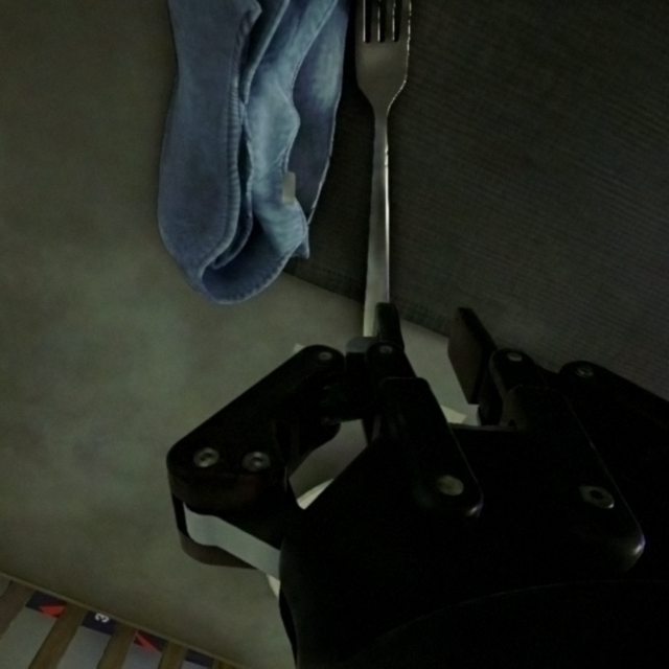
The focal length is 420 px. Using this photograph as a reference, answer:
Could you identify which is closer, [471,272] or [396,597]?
[396,597]

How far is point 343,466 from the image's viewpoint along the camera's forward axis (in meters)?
0.306

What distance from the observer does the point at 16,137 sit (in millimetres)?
219

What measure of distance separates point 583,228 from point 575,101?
63mm

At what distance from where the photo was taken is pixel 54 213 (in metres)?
0.235

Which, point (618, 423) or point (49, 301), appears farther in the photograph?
point (49, 301)

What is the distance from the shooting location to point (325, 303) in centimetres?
25.3

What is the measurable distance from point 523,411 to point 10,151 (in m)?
0.276

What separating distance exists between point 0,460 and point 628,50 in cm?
46.5

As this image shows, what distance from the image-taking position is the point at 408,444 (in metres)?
0.083

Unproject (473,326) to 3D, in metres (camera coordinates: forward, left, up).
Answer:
(0.149, -0.049, 0.003)

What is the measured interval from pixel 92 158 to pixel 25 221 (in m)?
0.057

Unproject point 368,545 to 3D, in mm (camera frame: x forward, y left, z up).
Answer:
(70, -6, -35)

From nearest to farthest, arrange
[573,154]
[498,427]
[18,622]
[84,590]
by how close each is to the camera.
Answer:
[498,427] → [573,154] → [84,590] → [18,622]

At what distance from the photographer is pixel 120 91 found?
0.685 ft

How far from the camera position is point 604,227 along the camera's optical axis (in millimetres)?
225

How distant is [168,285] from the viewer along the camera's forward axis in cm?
25.1
